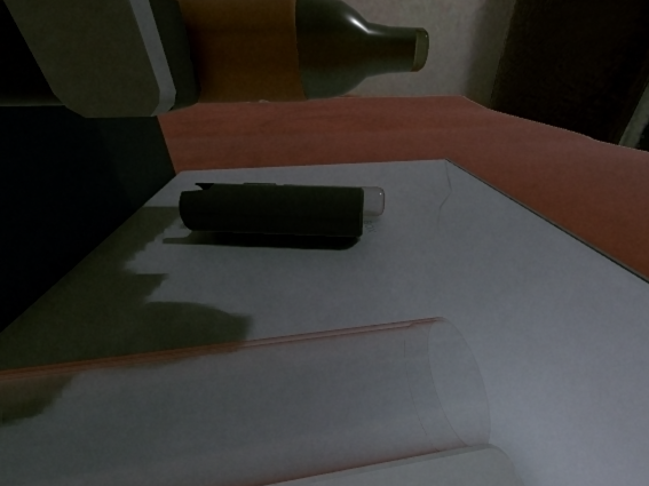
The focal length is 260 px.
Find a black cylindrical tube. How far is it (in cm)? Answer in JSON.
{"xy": [285, 217], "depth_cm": 12.7}
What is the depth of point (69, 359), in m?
0.08
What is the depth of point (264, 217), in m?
0.13
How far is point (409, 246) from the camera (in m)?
0.13
